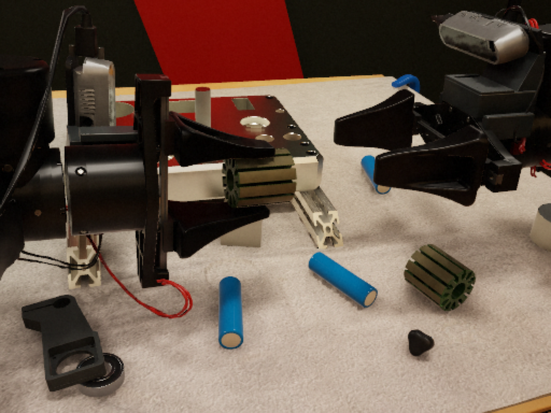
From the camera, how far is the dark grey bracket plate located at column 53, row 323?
About 41.7 centimetres.
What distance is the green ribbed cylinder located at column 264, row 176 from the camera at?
About 39.5 centimetres.
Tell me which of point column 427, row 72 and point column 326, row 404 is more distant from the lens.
Point column 427, row 72.
